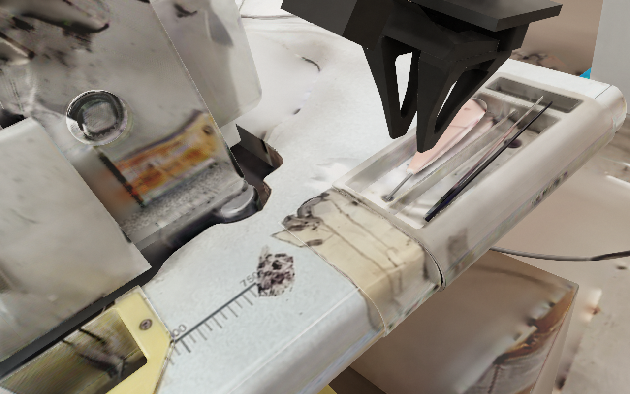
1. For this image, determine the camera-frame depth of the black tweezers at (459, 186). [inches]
Estimated at 12.8 in.
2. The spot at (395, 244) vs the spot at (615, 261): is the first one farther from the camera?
No
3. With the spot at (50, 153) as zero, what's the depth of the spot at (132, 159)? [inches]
It's 2.0 in farther away.
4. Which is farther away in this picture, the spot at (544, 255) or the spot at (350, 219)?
The spot at (544, 255) is the more distant one.
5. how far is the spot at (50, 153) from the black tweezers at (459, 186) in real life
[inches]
Looks like 9.5 in.
